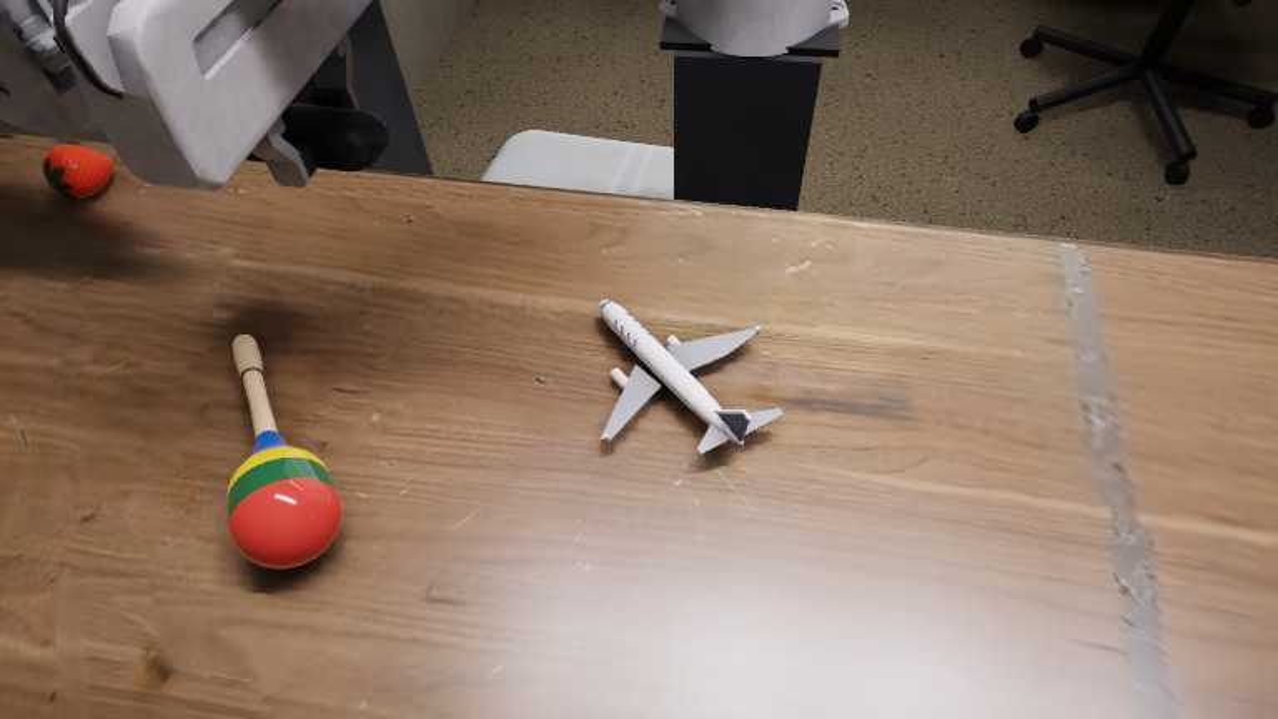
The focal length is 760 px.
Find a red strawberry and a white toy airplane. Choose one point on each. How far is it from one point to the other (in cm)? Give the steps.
Red strawberry: pixel (69, 175), depth ≈ 60.4 cm
White toy airplane: pixel (656, 357), depth ≈ 47.9 cm
Offset across the image ≈ 48.5 cm
Depth offset = 60.4 - 47.9 = 12.5 cm
Straight-line distance = √(offset across the image² + depth offset²) = √(48.5² + 12.5²) = 50.1 cm
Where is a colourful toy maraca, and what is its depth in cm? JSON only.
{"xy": [265, 528], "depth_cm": 38.7}
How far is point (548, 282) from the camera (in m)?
0.55
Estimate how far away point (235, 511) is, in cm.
39.3
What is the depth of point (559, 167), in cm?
136.0
